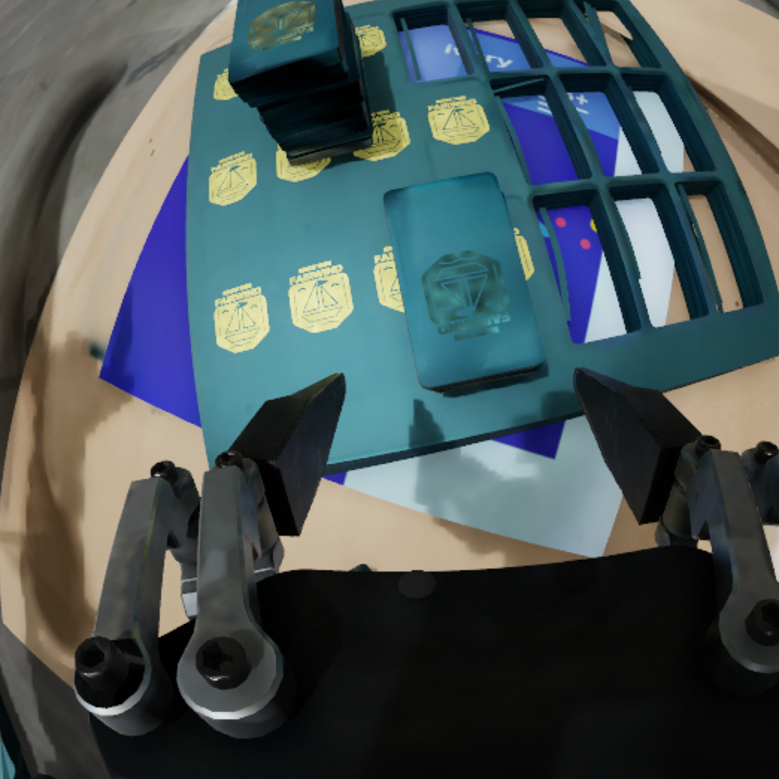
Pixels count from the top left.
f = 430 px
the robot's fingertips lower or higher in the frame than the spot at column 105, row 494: higher
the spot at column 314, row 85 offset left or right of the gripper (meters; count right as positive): -0.065
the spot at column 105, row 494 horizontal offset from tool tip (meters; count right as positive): -0.243
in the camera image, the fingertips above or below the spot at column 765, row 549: above
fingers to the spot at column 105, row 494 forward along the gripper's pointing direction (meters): 0.049
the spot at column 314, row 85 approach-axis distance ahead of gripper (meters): 0.070
